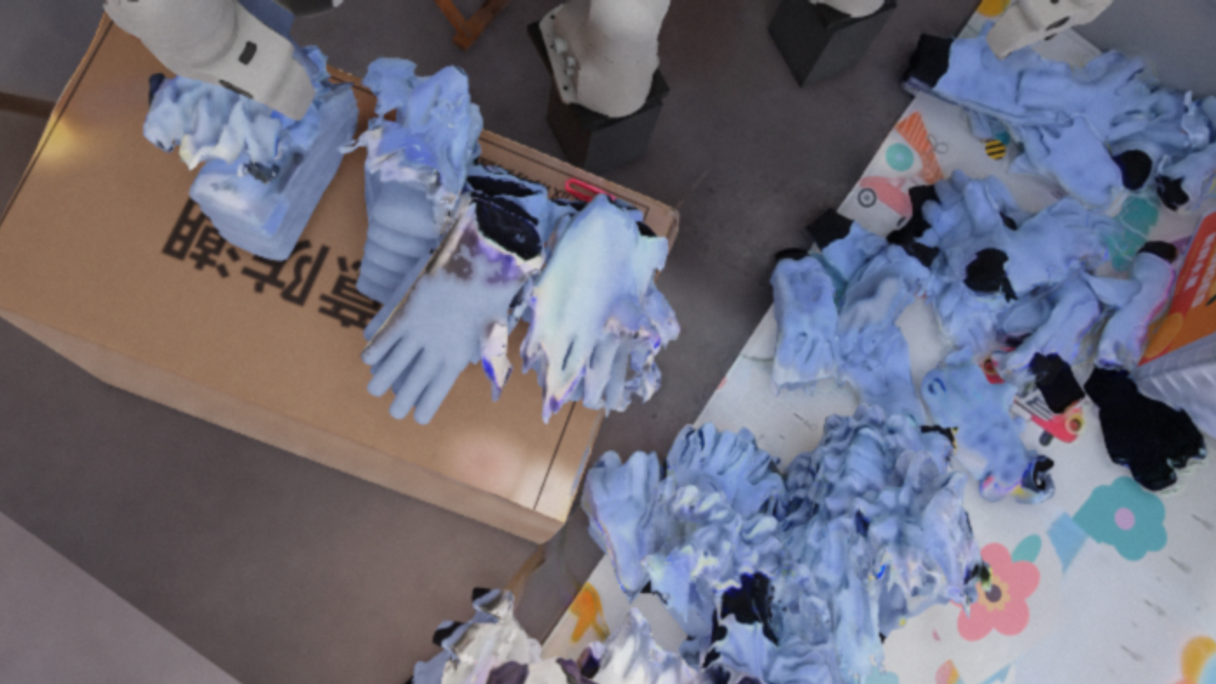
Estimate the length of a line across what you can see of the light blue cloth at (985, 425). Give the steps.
Actual size ~ 31.5 cm
Edges: (949, 352), (1024, 504)
Apparent size = sqrt((1024 - 949)**2 + (504 - 352)**2) = 169 px
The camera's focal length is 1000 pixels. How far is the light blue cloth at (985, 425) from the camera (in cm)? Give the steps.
Distance from the camera = focal length * actual size / apparent size = 1000 * 31.5 / 169 = 186.4 cm
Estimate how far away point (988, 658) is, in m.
1.822
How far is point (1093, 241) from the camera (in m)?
1.904
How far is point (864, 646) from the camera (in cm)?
159.0
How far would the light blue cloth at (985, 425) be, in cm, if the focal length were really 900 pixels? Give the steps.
Distance from the camera = focal length * actual size / apparent size = 900 * 31.5 / 169 = 167.8 cm
